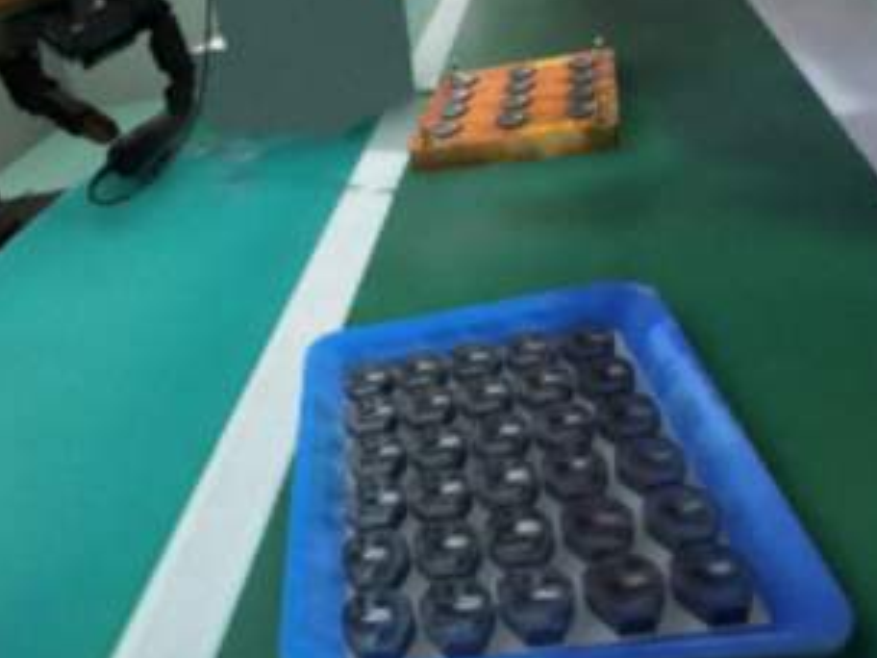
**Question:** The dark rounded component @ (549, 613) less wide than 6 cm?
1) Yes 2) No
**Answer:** 1

